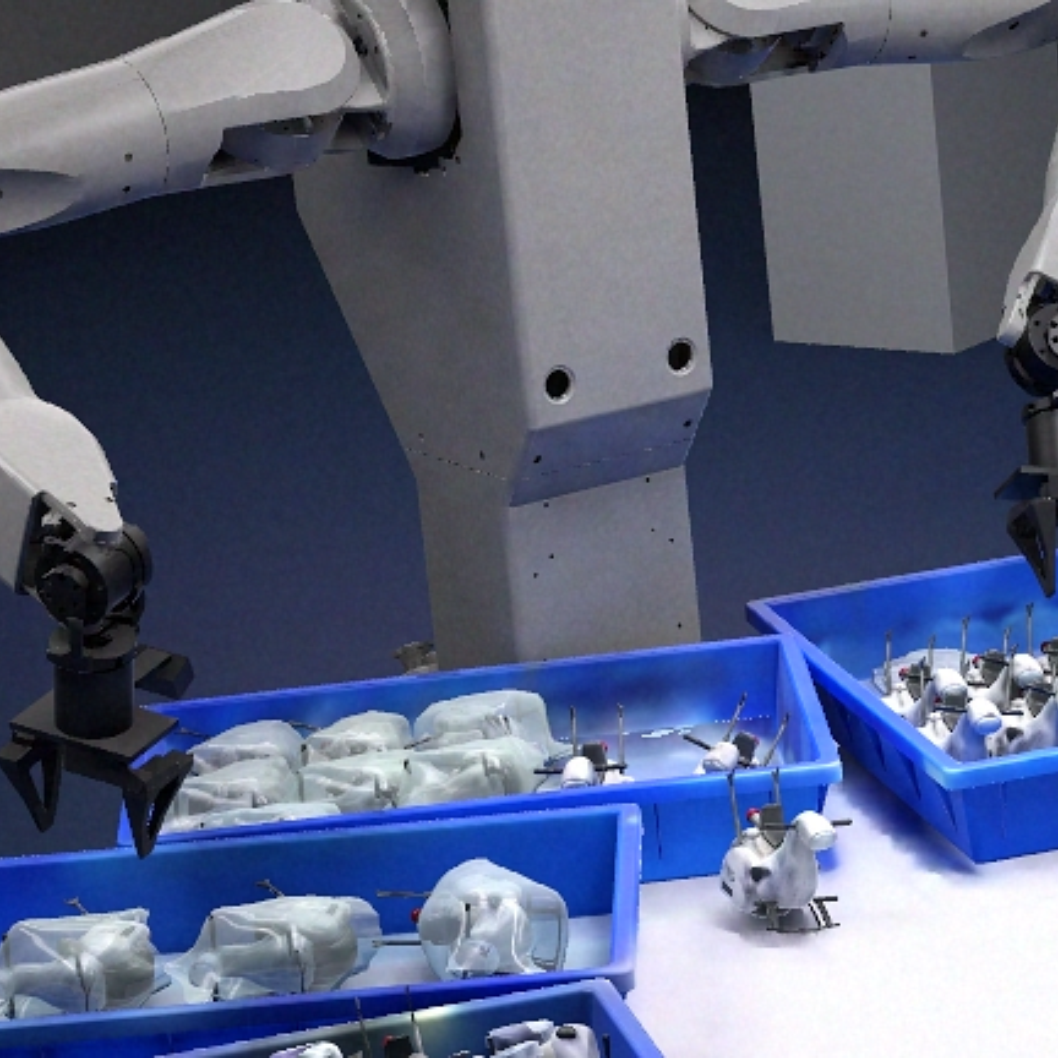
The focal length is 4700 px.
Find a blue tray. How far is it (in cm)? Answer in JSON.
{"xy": [615, 1015], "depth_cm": 313.8}
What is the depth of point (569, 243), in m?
3.865
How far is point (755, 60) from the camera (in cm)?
405.9
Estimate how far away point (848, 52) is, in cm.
409.1
